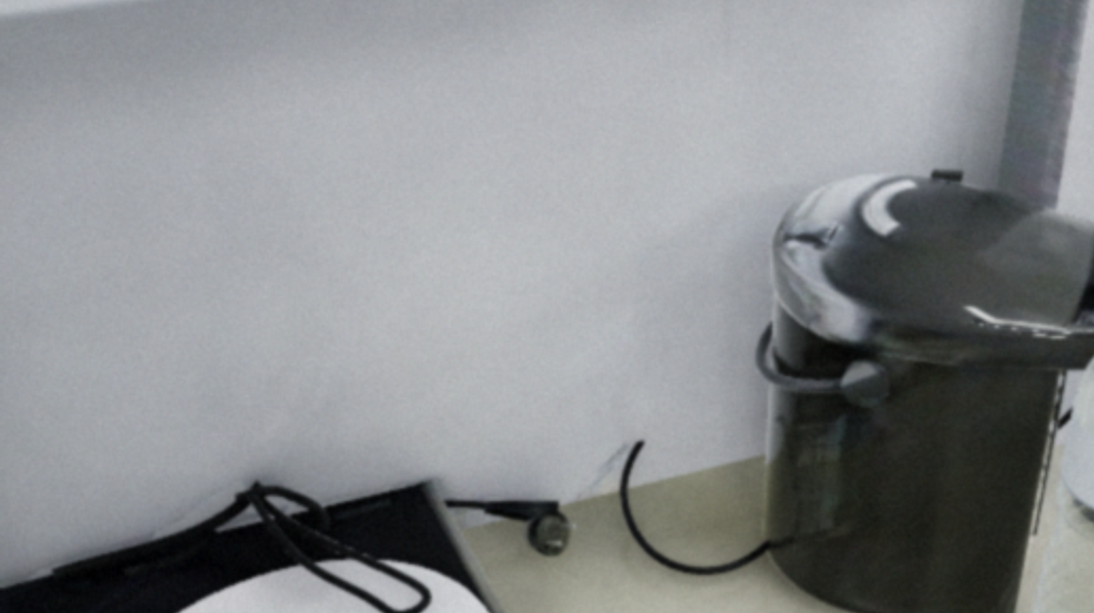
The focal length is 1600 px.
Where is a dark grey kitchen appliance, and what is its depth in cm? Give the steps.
Location: (946, 389)
Endpoints: (849, 612), (1004, 194)
Apparent span = √((1004 - 849)² + (612 - 194)²) = 446 px
Actual span ≈ 33.1 cm
Distance = focal length · actual span / apparent span = 1600 · 33.1 / 446 = 118.7 cm
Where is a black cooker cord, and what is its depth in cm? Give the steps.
Location: (64, 571)
Endpoints: (55, 579), (247, 508)
Apparent span = √((247 - 55)² + (579 - 508)²) = 205 px
Actual span ≈ 14.6 cm
Distance = focal length · actual span / apparent span = 1600 · 14.6 / 205 = 114.0 cm
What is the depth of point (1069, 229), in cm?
111.9
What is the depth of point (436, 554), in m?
1.196
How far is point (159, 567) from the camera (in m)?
1.179
